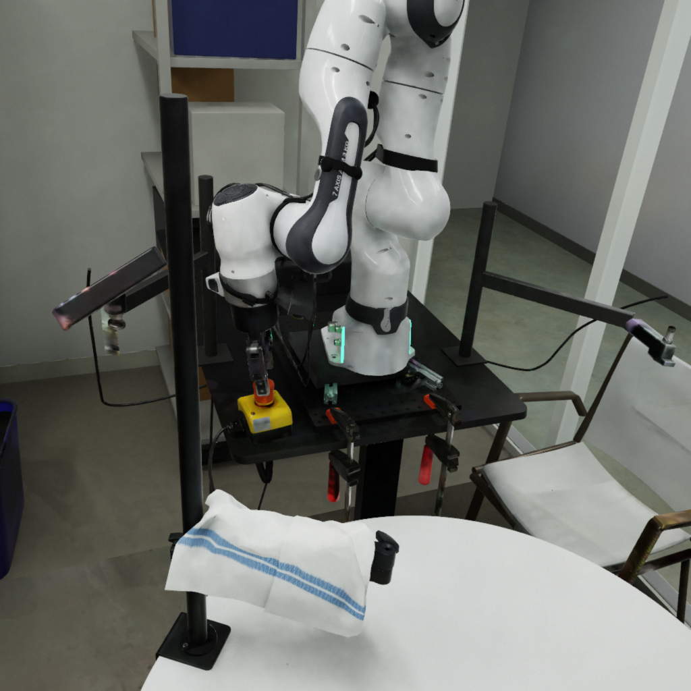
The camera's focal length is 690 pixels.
how far away is the black stand near <180, 238> from the camera in this shot
Use meters.
Answer: 0.705m
Between point <641, 538> and the yellow emergency stop box near <268, 420>, which is at greater depth?
Answer: point <641, 538>
Would the white towel near <295, 568> be more than 0.6m from the camera in this shot?
Answer: yes
